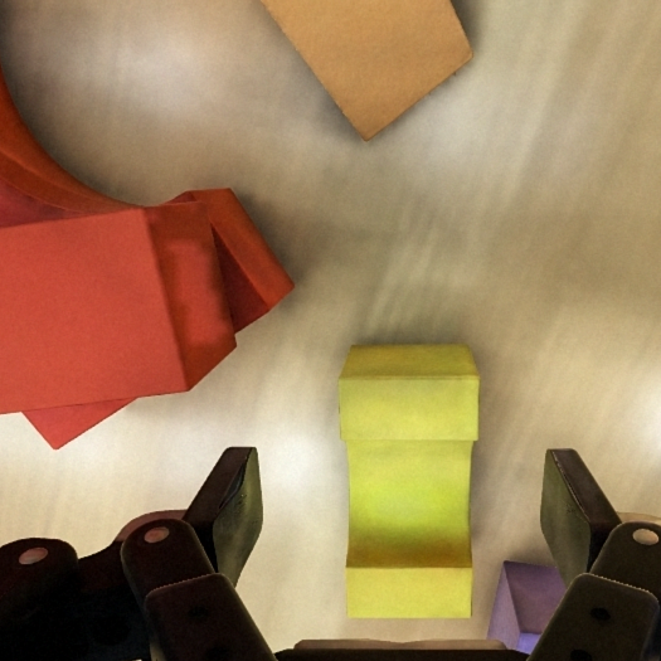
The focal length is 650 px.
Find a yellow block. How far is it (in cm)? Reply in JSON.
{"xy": [407, 423], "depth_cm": 17.3}
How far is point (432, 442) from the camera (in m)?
0.187
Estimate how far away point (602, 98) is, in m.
0.180
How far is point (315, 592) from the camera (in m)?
0.236
